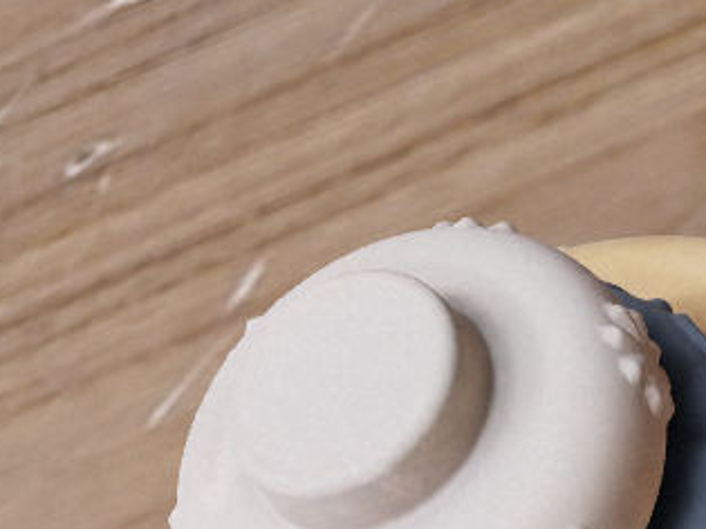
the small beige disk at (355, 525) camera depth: 45.4 centimetres.
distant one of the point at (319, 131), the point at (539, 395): The point at (319, 131).
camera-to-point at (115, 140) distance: 58.2 centimetres.
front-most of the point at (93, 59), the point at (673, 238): The point at (673, 238).
